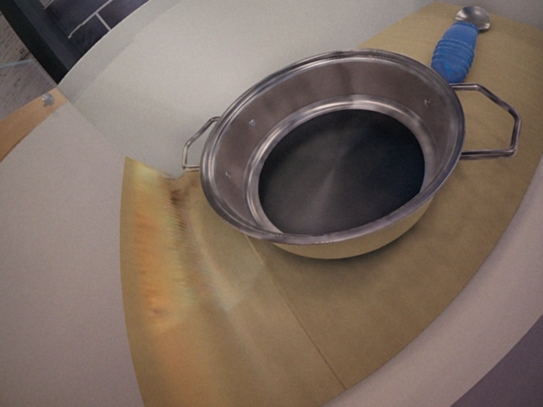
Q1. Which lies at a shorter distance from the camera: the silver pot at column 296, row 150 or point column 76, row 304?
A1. point column 76, row 304

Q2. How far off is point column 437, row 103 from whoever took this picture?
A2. 6.5 centimetres

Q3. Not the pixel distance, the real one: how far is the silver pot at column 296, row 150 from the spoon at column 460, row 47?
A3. 11.3 centimetres

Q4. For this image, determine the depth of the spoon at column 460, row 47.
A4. 7.9 centimetres

